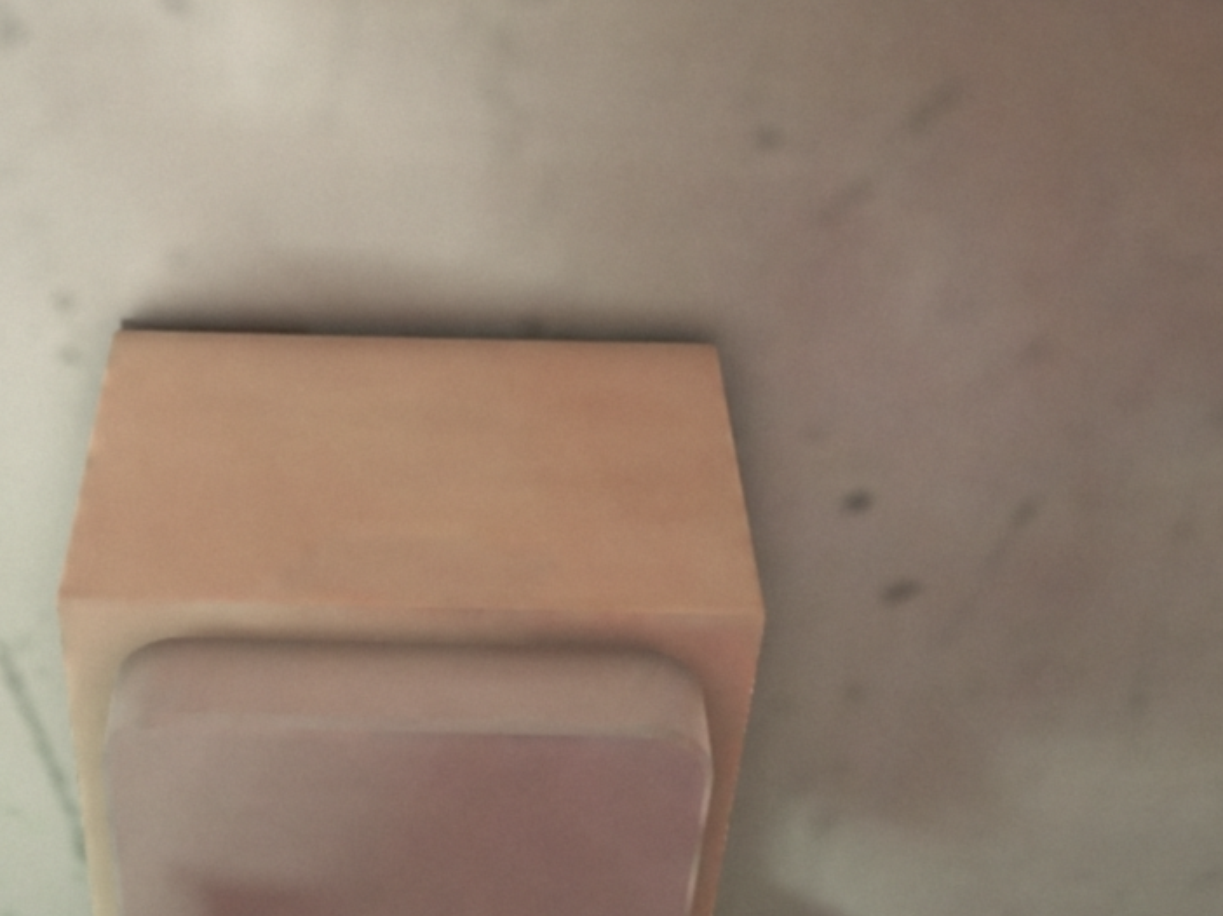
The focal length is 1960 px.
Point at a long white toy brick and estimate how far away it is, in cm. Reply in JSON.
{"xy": [403, 704], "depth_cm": 8.5}
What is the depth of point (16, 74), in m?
0.095
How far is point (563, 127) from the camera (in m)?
0.096
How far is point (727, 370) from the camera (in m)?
0.104
